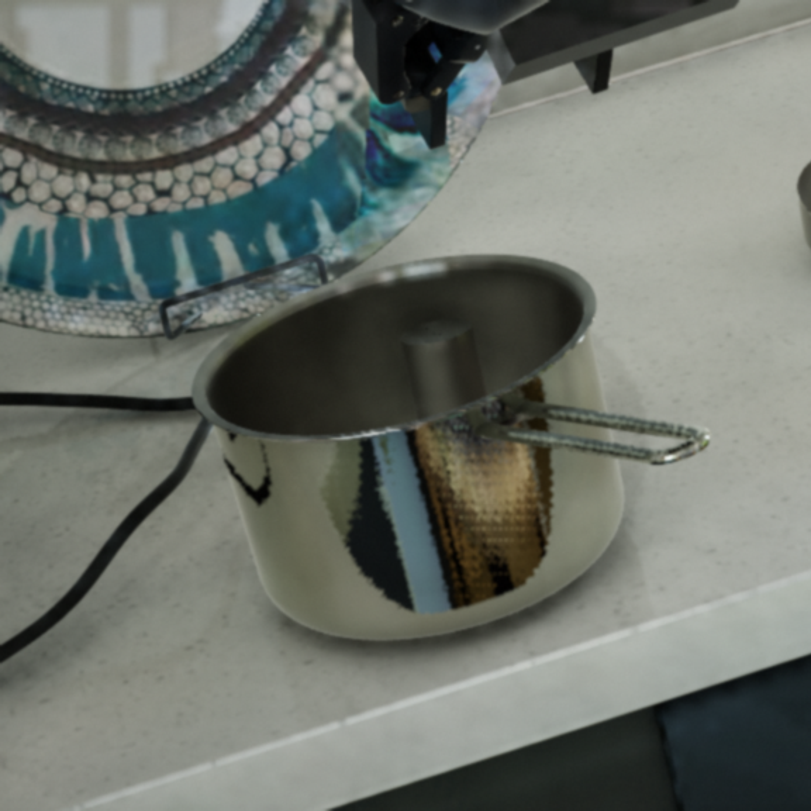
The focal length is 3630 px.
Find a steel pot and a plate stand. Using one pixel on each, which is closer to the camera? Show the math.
Steel pot: at (361, 496), depth ≈ 145.4 cm
Plate stand: at (269, 287), depth ≈ 183.6 cm
Compare the depths: 145.4 < 183.6
Closer to the camera: steel pot
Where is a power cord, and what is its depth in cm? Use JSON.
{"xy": [164, 494], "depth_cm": 158.8}
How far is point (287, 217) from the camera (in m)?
1.875
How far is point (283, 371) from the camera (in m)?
1.579
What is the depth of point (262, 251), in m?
1.870
